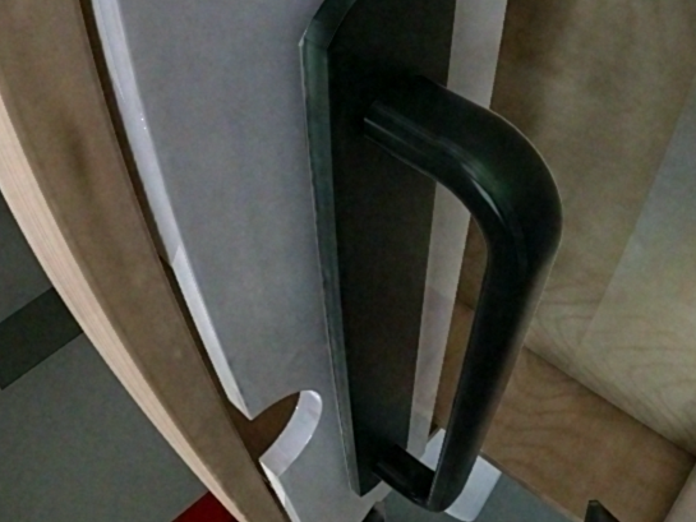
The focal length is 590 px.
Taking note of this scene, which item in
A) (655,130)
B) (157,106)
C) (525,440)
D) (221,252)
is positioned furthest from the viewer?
(525,440)

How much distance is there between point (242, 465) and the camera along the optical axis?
0.15 meters

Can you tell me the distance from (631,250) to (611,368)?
81 mm

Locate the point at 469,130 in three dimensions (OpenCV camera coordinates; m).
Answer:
(0.017, -0.018, 0.080)

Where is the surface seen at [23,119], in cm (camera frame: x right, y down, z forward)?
(-3.7, -1.4, 5.9)

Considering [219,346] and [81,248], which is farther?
[219,346]

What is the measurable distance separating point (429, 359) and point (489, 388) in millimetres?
93

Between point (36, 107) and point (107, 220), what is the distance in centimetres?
2.1

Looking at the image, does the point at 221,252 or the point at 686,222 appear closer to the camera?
the point at 221,252

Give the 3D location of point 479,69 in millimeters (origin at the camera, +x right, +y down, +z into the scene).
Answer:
(27, -40, 116)

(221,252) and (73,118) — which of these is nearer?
(73,118)

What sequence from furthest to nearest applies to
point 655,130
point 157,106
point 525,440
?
point 525,440 > point 655,130 > point 157,106

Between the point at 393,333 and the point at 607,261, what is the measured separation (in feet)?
0.45

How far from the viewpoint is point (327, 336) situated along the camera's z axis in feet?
0.42

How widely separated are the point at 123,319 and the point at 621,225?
19.8cm

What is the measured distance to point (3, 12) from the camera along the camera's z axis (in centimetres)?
5.0

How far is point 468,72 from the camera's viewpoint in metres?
0.11

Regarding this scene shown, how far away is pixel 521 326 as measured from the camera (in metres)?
0.10

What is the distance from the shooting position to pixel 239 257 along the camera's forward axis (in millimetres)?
91

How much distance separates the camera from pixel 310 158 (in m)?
0.09

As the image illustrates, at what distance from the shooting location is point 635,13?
164mm

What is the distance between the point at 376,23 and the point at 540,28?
0.484ft

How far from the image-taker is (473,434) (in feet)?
0.43
